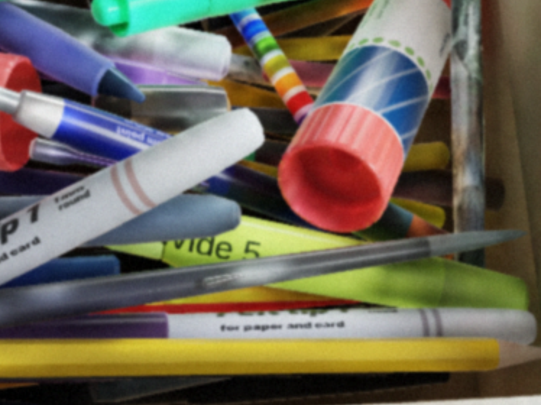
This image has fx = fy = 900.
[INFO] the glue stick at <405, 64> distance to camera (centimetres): 22.3
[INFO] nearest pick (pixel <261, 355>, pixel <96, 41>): pixel <261, 355>
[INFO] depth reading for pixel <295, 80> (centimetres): 24.7
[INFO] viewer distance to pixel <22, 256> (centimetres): 18.3
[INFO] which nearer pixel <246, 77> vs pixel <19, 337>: pixel <19, 337>
